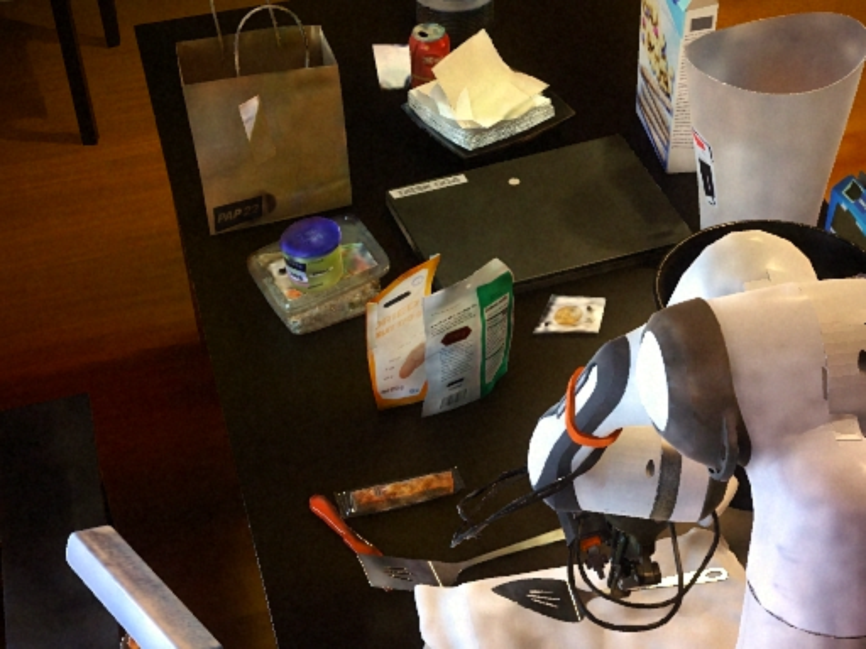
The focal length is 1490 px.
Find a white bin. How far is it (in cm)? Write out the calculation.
Location: (789, 75)
Edges: (692, 122), (848, 118)
Size in pixels = sqrt((848 - 692)^2 + (122 - 118)^2) = 156 px
Real size: about 20.7 cm
Distance from the camera = focal length * real size / size in pixels = 1490 * 20.7 / 156 = 197.7 cm
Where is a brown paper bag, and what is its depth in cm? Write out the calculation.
Location: (278, 119)
Edges: (189, 121), (341, 92)
Size in pixels = sqrt((341 - 189)^2 + (121 - 92)^2) = 155 px
Real size: about 21.9 cm
Distance from the camera = focal length * real size / size in pixels = 1490 * 21.9 / 155 = 210.5 cm
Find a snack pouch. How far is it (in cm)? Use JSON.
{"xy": [452, 337], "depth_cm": 184.2}
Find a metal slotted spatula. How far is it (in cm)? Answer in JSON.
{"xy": [515, 587], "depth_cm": 160.4}
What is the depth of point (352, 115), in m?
2.485
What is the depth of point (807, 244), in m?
1.767
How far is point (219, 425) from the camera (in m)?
3.020
